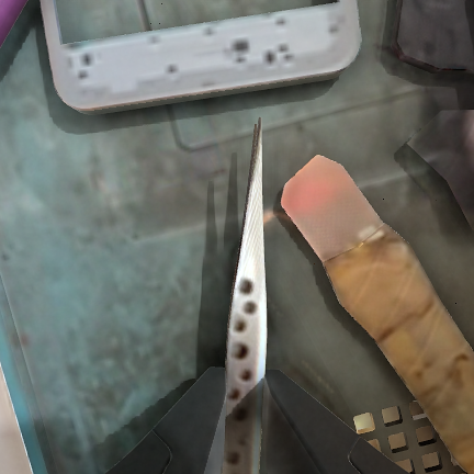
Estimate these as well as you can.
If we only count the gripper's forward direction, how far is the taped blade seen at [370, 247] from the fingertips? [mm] 8
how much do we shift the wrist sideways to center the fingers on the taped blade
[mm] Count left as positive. -33
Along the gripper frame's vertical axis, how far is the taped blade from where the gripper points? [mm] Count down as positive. -35
